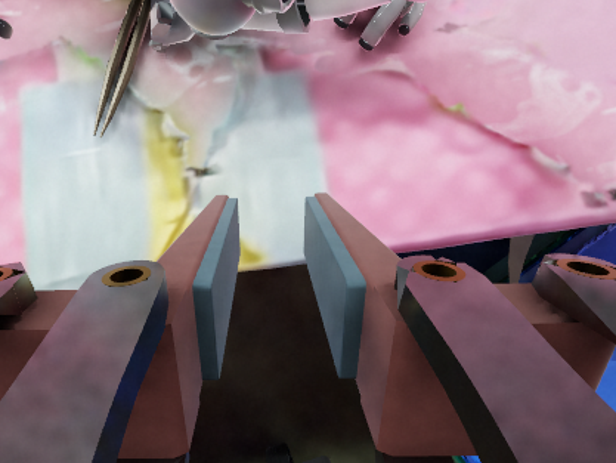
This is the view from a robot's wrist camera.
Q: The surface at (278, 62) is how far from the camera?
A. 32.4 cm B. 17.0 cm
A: B.
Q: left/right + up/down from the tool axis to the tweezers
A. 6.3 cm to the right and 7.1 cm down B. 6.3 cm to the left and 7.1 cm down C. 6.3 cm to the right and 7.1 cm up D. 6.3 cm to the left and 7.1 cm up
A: D.
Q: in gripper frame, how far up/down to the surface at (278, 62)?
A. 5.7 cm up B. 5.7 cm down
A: A.
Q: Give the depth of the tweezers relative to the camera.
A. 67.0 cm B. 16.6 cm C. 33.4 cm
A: B.
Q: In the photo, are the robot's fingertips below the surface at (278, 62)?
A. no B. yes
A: B.
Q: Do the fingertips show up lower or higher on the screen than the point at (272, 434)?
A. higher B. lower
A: A.
